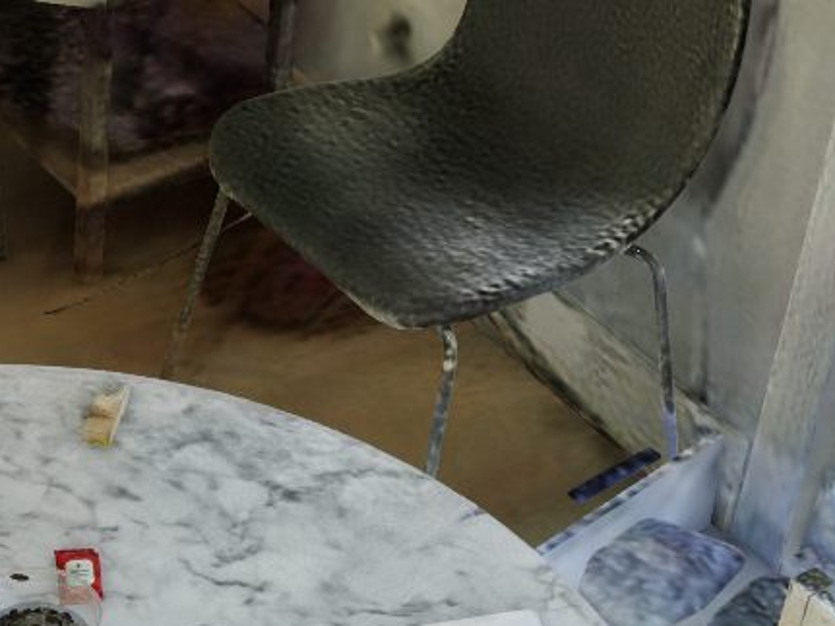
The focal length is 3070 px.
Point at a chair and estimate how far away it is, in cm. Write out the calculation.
Position in the image: (558, 150)
Opposite edges: (213, 175), (644, 248)
Size in the image = √((644 − 213)² + (248 − 175)²) = 437 px
True size ≈ 50.2 cm
Distance from the camera = focal length × true size / size in the image = 3070 × 50.2 / 437 = 352.7 cm
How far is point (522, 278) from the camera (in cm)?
335.3
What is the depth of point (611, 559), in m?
3.54
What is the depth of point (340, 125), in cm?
357.6
